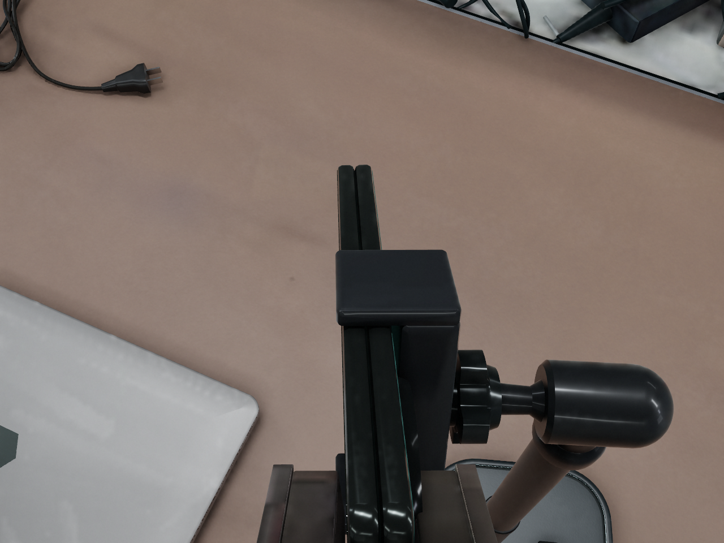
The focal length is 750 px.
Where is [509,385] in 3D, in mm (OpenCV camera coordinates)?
(41, 32, 210)

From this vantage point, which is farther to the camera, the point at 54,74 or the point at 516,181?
the point at 54,74

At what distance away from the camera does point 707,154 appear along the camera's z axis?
2.166ft

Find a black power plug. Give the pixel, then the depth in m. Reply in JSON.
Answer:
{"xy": [128, 84], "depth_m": 0.682}

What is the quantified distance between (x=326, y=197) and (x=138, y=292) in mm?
173

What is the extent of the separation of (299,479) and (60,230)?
515mm

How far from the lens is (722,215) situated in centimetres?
62.9

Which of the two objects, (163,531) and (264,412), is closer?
(163,531)

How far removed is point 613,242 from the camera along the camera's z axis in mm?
617

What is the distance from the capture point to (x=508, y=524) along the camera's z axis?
1.099 feet

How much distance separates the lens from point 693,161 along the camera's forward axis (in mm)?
657

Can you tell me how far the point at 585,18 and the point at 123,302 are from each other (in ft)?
1.645

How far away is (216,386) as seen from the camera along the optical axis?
541mm

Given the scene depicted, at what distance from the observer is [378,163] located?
0.655m

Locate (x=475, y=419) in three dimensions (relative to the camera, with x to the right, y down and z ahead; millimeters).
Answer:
(30, 39, 197)

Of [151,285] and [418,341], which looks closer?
[418,341]

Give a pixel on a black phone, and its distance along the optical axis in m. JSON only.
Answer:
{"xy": [393, 481], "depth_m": 0.139}

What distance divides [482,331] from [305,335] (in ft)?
0.448

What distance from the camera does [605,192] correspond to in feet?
2.102
